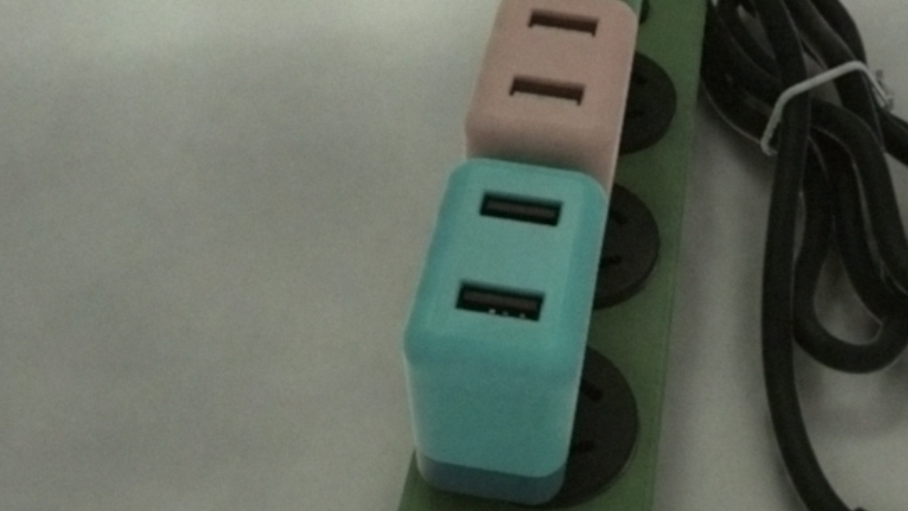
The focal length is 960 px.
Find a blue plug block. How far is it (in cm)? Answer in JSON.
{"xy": [482, 372], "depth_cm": 13.4}
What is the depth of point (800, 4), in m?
0.265
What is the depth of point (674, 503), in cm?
20.8
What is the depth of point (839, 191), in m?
0.239
